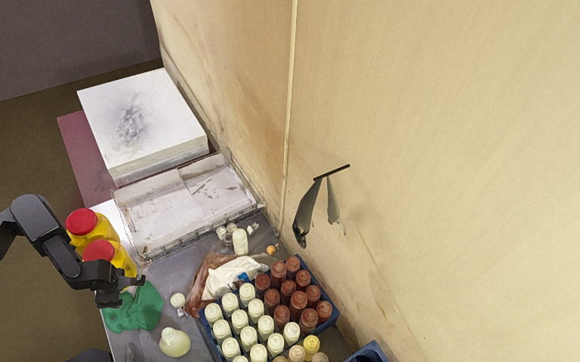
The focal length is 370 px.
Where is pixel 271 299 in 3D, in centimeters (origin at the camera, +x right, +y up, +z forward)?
(-6.7, -42.7, 134.2)

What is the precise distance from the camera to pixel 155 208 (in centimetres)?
172.4

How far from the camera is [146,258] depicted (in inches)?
60.06

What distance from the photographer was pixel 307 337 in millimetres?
1287

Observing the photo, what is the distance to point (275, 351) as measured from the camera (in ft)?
4.18

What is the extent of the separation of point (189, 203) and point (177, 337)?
0.67m

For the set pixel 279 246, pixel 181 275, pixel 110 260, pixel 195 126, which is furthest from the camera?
pixel 195 126

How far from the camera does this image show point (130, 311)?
141.9cm

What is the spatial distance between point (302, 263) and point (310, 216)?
59.1cm

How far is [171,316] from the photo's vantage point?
57.00 inches

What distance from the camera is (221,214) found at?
1716mm

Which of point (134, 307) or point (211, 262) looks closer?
point (134, 307)

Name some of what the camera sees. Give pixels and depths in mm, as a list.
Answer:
- paper-lined wire tray [211,204]: 1750 mm
- white sauce bottle [292,332]: 1275 mm
- white square block [130,122]: 1982 mm
- green cloth [132,317]: 1407 mm
- pale green bottle [173,348]: 1257 mm

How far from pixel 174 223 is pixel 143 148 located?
0.47m

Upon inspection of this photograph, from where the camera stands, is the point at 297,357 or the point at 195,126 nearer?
the point at 297,357

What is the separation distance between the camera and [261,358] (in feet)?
4.04

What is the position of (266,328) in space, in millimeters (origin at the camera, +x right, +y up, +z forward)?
(-83, -513, 1289)

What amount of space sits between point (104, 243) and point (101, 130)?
2.679ft
